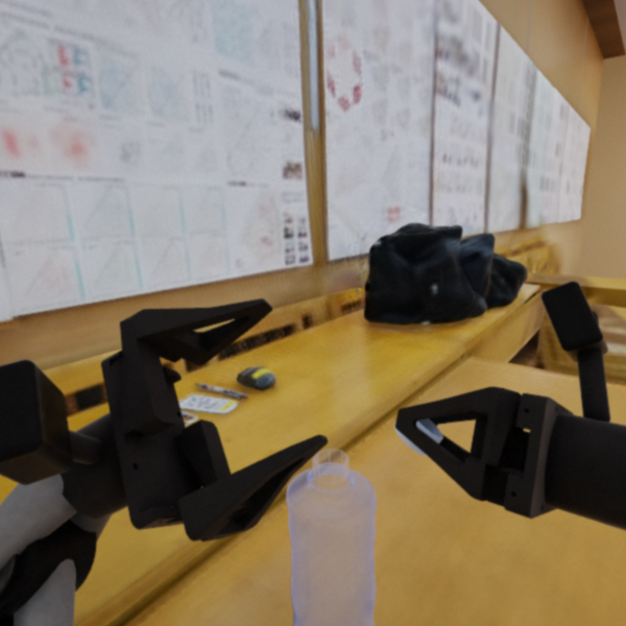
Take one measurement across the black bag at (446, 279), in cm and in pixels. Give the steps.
True size: about 30.5 cm
Opposite edges: (443, 323), (450, 226)
Size in pixels = sqrt((450 - 443)^2 + (323 - 226)^2) = 97 px
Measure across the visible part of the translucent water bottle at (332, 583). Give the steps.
True size: about 6.7 cm
Opposite edges: (290, 583), (375, 583)
Size in pixels = 375 - 290 = 85 px
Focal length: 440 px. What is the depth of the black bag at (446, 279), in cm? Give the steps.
Depth = focal length * true size / size in pixels = 440 * 30.5 / 97 = 138.4 cm
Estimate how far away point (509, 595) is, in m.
0.476
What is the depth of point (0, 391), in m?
0.178
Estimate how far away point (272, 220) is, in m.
1.229
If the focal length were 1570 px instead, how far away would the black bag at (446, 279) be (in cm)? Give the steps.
Depth = focal length * true size / size in pixels = 1570 * 30.5 / 97 = 493.7 cm
